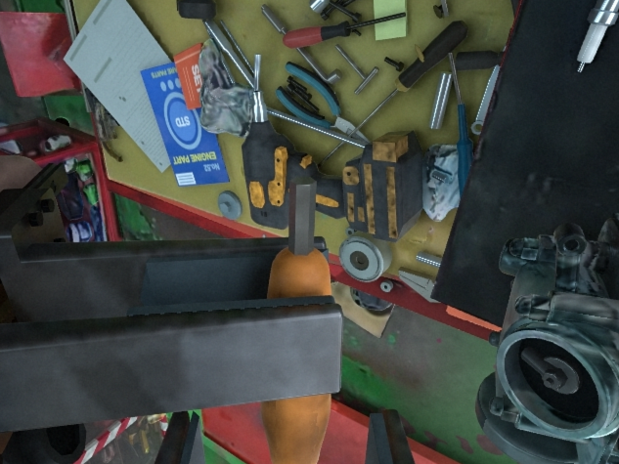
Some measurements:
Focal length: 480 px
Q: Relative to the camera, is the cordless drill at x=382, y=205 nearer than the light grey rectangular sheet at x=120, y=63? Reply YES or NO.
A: YES.
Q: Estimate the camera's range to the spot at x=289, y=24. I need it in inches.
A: 25.7
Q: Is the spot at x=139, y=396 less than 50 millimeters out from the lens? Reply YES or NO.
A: NO.
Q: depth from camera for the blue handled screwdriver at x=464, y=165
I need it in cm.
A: 57.3
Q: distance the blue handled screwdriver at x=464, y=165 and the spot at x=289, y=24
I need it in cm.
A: 29.8
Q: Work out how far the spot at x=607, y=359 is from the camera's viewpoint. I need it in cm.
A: 20.3
